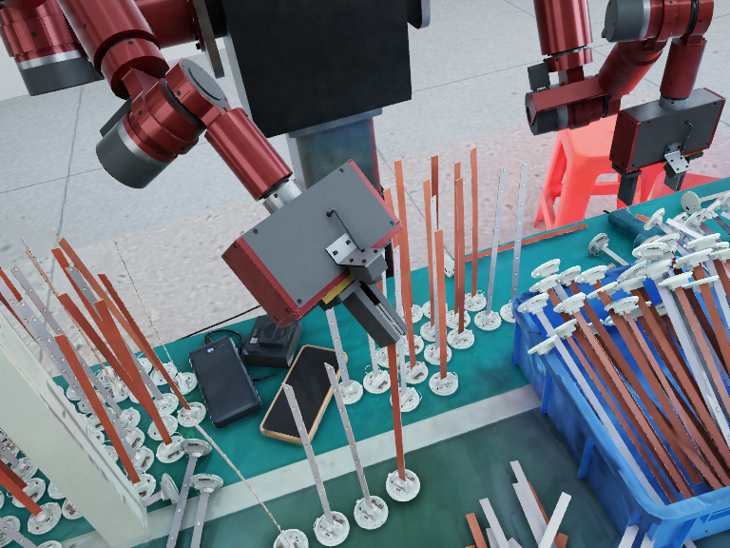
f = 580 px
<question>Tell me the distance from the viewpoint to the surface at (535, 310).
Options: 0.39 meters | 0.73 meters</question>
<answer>0.73 meters</answer>
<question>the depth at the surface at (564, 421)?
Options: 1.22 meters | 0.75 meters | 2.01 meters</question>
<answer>0.75 meters</answer>
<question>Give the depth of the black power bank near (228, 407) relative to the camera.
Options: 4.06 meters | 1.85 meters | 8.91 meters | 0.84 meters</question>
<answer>0.84 meters</answer>
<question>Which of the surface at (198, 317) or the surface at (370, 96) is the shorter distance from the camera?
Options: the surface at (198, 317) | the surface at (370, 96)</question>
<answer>the surface at (370, 96)</answer>
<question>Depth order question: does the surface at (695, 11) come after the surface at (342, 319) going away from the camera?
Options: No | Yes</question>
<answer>No</answer>
